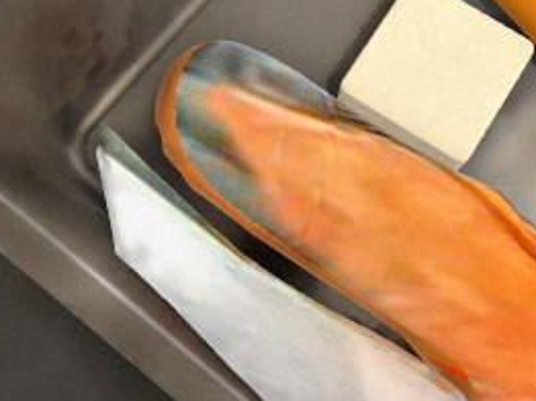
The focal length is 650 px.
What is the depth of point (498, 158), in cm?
19.6
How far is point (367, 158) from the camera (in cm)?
17.5
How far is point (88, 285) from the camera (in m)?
0.135
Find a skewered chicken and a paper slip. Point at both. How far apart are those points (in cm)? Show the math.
Skewered chicken: at (307, 185), depth: about 17.6 cm
Paper slip: at (293, 361), depth: about 15.2 cm
Offset across the image: about 4.2 cm
Depth offset = 17.6 - 15.2 = 2.4 cm
Total distance = sqrt(offset across the image^2 + depth offset^2) = sqrt(4.2^2 + 2.4^2) = 4.8 cm
